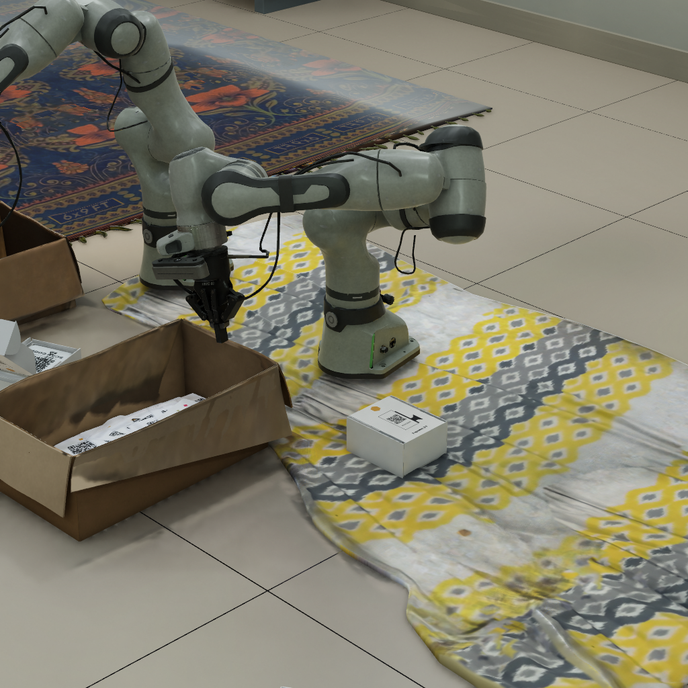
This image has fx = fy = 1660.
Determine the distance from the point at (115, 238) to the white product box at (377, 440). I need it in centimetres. 127 centimetres
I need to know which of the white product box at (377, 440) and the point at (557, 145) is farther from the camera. the point at (557, 145)
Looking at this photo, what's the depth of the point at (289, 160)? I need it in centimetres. 461 centimetres
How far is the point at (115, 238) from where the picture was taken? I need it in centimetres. 413 centimetres
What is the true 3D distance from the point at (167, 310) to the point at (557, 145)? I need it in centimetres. 150 centimetres
